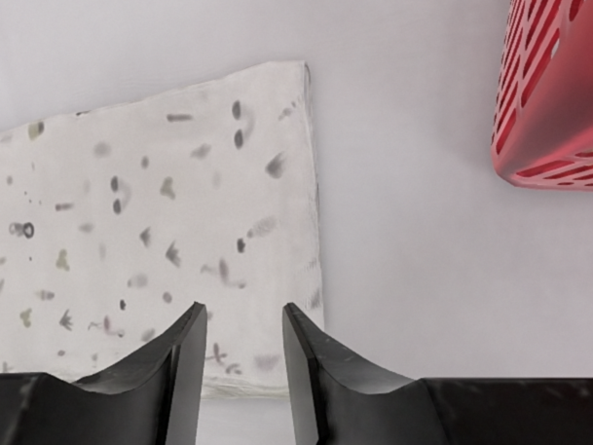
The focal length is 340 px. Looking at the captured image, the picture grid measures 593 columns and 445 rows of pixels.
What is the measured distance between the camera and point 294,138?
1.000 ft

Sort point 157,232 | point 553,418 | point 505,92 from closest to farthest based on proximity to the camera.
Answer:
1. point 553,418
2. point 505,92
3. point 157,232

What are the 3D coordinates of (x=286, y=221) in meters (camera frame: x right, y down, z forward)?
(-0.013, 0.002, 0.288)

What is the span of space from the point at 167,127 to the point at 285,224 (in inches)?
6.15

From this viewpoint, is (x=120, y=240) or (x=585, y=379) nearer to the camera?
(x=585, y=379)

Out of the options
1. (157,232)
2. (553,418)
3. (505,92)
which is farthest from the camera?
(157,232)

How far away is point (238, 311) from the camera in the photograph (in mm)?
280

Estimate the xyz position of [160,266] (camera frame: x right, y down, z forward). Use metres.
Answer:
(-0.133, 0.042, 0.305)

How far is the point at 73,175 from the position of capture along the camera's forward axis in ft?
1.085

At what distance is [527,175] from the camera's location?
25.4cm

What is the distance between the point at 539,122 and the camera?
0.614ft

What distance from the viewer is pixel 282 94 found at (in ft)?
1.015

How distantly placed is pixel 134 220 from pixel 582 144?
31.5 cm

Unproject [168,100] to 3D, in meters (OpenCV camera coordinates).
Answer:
(-0.123, -0.109, 0.320)

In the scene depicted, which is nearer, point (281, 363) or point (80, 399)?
point (80, 399)

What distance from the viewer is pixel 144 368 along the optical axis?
0.075 meters

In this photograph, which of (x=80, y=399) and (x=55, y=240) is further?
(x=55, y=240)

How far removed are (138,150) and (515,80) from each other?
11.55 inches

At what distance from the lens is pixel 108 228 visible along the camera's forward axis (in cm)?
32.1

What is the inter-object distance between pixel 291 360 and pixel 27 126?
0.402 metres

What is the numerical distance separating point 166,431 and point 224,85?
0.296 metres

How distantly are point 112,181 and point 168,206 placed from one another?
0.236 ft

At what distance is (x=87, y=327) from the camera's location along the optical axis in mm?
304
